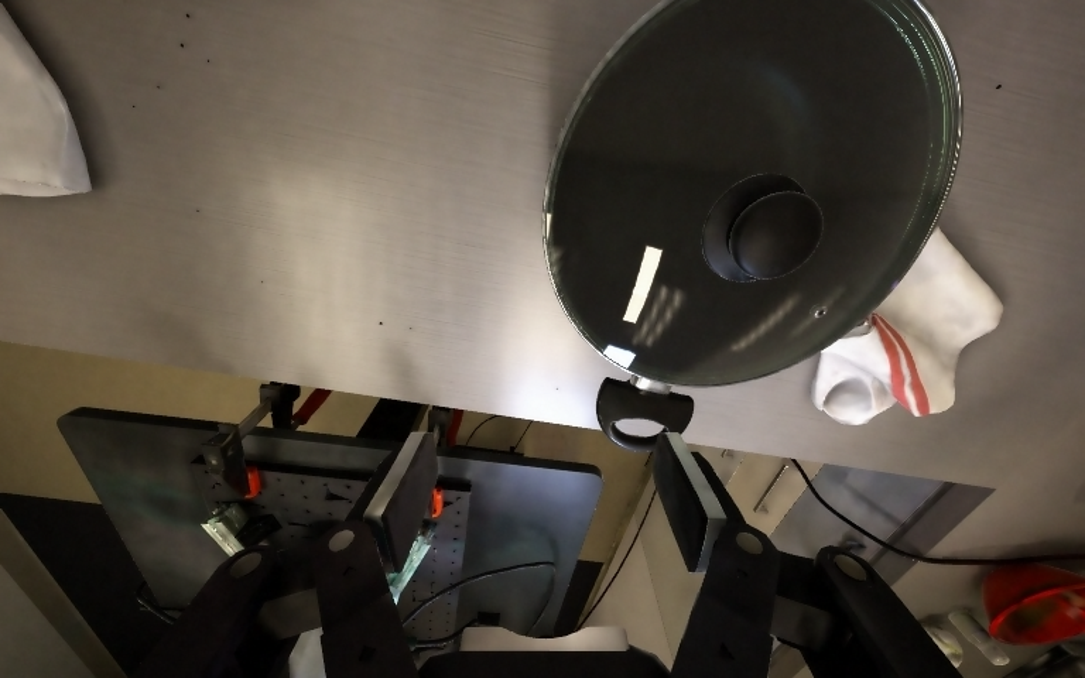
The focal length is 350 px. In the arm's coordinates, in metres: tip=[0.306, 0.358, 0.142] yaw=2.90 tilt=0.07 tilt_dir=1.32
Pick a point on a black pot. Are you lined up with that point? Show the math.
Black pot: pixel (618, 399)
Going straight down, the gripper lands at: (542, 271)
Gap right in the image ~ 0.062 m
Gap up in the image ~ -0.077 m
Image right, in the arm's axes = (cos(yaw), sin(yaw)) = (cos(2.90), sin(2.90)) = (-0.971, 0.239)
Image up, in the arm's axes = (-sin(yaw), cos(yaw)) = (-0.239, -0.971)
Move = gap right * image right + gap up * image up = 0.062 * (-0.971, 0.239) + (-0.077) * (-0.239, -0.971) = (-0.042, 0.090) m
Target = tip + move = (0.306, 0.358) + (-0.042, 0.090) = (0.264, 0.448) m
Length of the move = sqrt((-0.042)**2 + 0.090**2) = 0.099 m
Lined up (within 0.02 m)? 0.099 >= 0.02, so no
